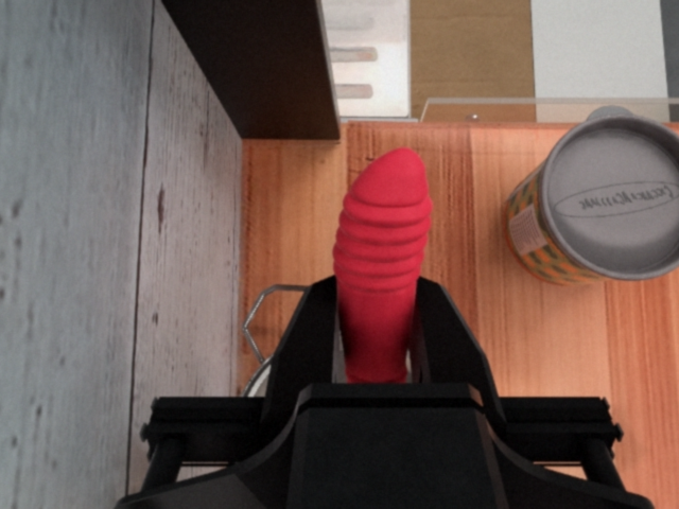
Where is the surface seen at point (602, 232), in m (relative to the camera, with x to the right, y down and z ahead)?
(0.104, -0.009, 0.207)

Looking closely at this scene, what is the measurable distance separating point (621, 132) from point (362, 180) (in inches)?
5.85

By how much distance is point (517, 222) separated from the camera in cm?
24.0

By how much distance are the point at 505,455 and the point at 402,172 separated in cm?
6.0

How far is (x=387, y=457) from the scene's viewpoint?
72 mm

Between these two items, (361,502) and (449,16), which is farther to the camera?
(449,16)

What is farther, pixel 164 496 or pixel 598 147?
pixel 598 147

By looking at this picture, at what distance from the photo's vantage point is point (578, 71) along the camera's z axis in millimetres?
394

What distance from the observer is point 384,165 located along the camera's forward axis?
0.12m

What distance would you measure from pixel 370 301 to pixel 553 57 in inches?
13.51

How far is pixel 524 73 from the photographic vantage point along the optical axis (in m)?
0.39

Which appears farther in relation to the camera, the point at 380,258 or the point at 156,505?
the point at 380,258

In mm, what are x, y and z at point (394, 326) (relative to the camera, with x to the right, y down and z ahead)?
(14, 19, 139)

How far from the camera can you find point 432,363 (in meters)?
0.12

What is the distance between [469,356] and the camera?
11.8cm

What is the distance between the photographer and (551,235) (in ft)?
0.68
